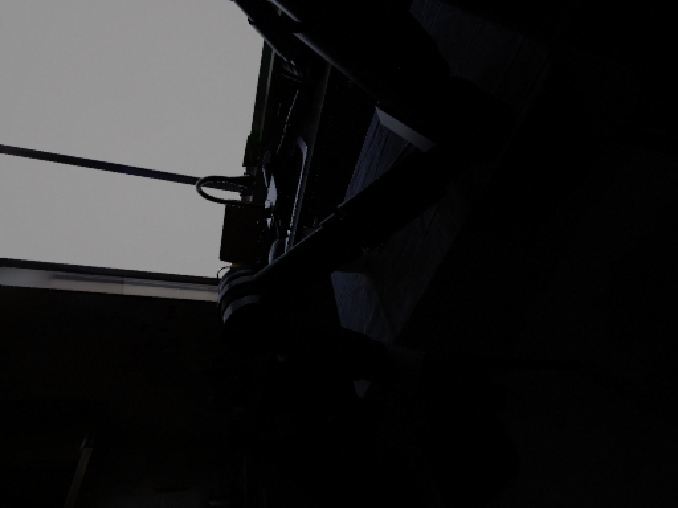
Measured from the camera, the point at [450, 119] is 399mm away.
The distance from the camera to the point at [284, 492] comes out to 2123mm.
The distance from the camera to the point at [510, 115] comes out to 395mm.
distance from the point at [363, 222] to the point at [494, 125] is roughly 170mm
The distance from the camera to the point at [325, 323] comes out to 373mm.
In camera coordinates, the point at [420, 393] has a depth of 346mm.
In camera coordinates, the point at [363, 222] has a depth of 367mm.
